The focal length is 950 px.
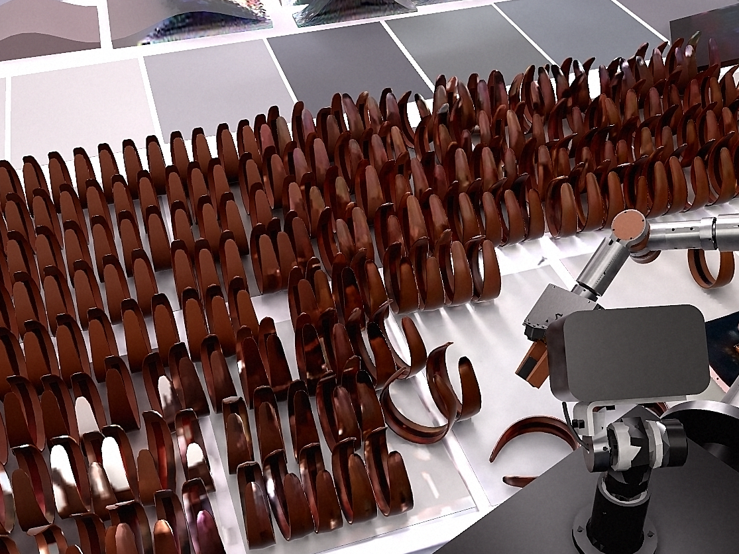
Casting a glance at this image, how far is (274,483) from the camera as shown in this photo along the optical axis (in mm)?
1526

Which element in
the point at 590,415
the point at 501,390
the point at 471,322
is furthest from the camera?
the point at 471,322

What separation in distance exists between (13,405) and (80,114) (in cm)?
127.0

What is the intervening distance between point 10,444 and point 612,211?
50.24 inches

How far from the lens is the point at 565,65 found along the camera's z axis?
2509mm

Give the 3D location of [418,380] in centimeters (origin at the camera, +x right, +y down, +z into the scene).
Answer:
(9.1, 19.4, 176.2)

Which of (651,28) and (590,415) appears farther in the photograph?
(651,28)

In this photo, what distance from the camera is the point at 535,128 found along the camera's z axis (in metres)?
2.23

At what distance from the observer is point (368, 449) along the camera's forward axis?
1.55 meters

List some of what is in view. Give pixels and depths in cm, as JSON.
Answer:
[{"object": "headband", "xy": [494, 287], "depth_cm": 186.1}]

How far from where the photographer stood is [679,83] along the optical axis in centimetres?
250.5

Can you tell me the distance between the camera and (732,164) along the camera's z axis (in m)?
2.08

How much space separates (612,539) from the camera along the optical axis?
778 millimetres

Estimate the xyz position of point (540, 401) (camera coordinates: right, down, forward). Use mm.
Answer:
(309, 225, 1707)

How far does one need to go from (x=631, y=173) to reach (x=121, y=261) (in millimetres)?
1157

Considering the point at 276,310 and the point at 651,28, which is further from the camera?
the point at 651,28

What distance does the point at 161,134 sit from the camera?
2.53m

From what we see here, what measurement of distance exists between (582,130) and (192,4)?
1388 mm
